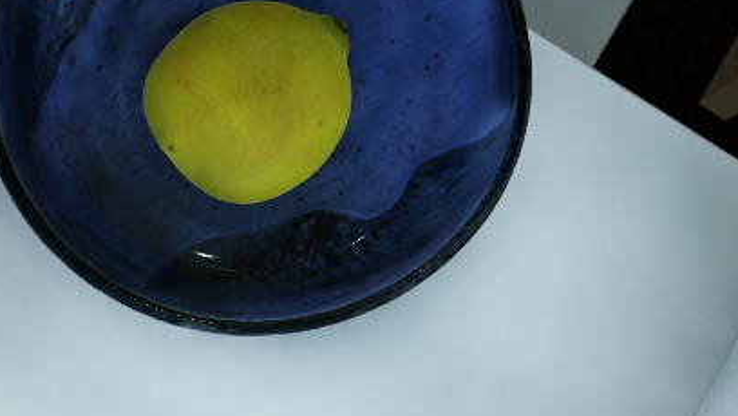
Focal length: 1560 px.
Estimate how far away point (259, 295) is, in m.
0.553
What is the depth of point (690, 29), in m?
1.420
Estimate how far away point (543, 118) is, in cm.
60.5
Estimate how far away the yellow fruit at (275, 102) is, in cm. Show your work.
Actual size ≈ 7.0 cm
Opposite edges: (143, 102), (350, 102)
Size in the image = 350 − 143 = 207 px
Distance = focal length × actual size / size in the image = 1560 × 7.0 / 207 = 52.8 cm
